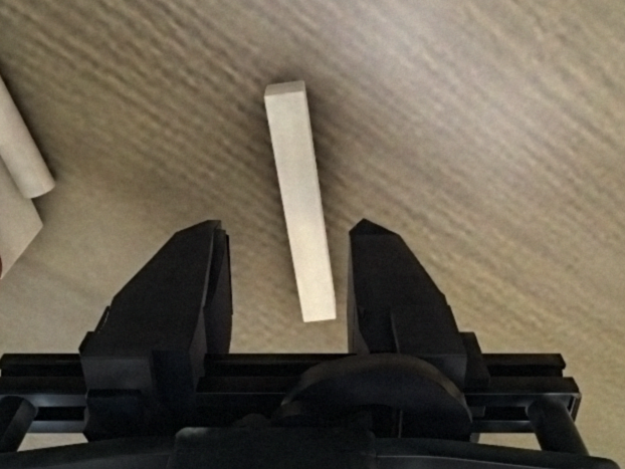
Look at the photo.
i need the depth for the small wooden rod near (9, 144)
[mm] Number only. 159
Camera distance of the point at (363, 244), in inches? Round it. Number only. 5
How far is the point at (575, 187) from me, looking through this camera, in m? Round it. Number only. 0.17
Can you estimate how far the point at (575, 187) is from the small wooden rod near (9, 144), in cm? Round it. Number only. 15
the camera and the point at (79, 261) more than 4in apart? Yep
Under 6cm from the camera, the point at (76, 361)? Nope
